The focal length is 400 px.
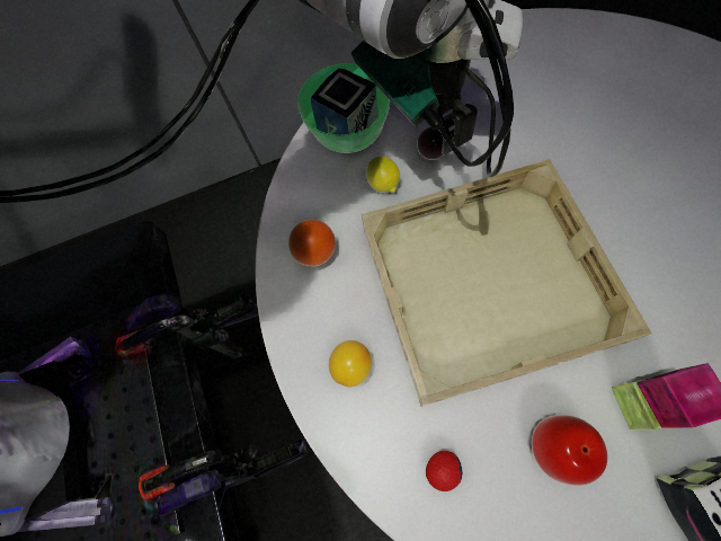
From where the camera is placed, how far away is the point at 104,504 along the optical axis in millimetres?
472

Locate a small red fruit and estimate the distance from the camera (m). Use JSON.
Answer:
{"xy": [437, 475], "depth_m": 0.470}

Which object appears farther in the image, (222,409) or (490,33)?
(222,409)

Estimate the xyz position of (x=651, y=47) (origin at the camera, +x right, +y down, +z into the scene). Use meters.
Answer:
(0.538, -0.411, 0.736)

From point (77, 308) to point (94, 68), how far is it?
801mm

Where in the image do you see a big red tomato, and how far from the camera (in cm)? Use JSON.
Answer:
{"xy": [579, 441], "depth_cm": 44.2}

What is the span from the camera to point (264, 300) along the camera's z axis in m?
0.615

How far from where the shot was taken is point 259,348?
135.2 centimetres

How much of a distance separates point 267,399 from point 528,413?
953mm

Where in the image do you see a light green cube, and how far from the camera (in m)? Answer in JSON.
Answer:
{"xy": [639, 411], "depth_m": 0.483}

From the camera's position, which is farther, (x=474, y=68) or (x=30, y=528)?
(x=474, y=68)

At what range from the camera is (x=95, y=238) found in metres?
1.574

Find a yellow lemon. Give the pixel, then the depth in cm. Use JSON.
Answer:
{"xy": [384, 168], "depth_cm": 62.5}

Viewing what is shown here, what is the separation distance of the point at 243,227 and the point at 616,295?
1.295 meters

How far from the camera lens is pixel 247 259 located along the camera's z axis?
148.2cm

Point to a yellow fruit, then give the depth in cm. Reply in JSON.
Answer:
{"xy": [349, 362], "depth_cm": 51.0}

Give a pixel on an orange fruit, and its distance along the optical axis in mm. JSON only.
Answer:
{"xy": [309, 239], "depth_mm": 569}

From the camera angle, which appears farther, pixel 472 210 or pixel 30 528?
pixel 472 210

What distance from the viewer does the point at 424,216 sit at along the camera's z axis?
0.640 metres

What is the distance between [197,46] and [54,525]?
1137 millimetres

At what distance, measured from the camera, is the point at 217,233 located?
1.535 m

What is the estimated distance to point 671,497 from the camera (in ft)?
1.490

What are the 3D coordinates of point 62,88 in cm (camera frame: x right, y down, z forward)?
(-80.2, -48.9, 107.2)
